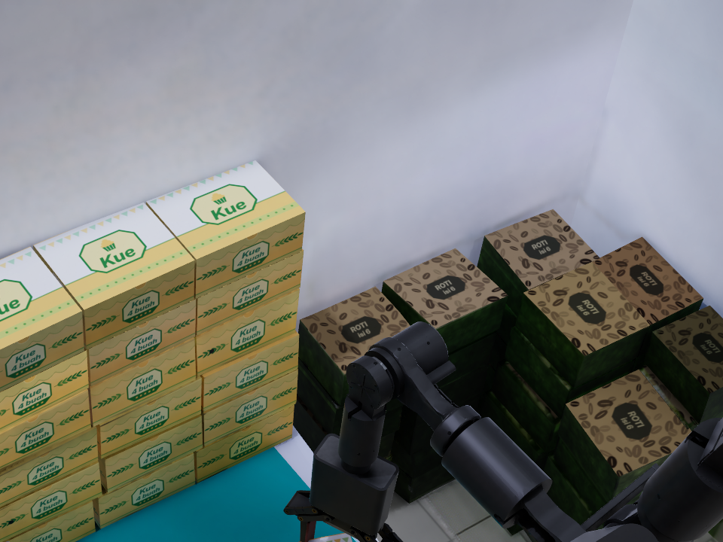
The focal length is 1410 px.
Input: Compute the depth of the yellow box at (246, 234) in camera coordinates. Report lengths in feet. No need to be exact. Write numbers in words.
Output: five feet
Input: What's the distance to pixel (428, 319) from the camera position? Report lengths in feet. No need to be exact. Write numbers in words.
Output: seven feet
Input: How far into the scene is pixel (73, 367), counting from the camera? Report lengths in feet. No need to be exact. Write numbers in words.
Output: five feet
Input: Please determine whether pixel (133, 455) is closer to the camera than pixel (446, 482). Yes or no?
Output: yes
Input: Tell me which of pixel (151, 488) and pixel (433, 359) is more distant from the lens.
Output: pixel (151, 488)
